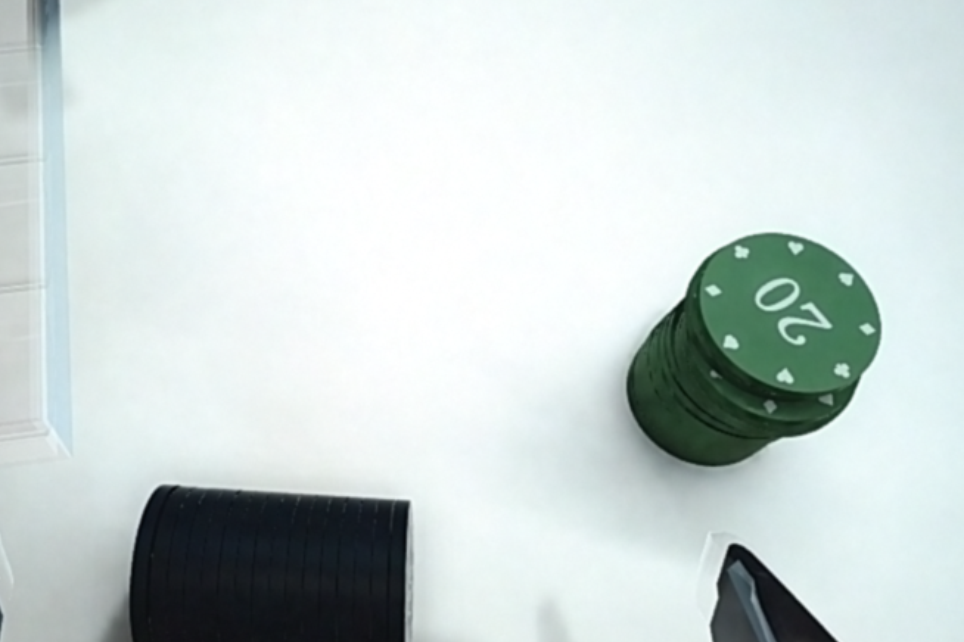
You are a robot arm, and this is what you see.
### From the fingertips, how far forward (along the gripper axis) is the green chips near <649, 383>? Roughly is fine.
0.10 m

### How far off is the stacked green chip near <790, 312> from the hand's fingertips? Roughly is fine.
0.13 m

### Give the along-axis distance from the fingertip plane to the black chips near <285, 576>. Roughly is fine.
0.05 m

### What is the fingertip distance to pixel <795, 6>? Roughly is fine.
0.28 m

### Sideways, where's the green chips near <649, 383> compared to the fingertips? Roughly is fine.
right: 0.07 m

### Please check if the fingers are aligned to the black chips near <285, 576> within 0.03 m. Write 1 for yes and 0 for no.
0

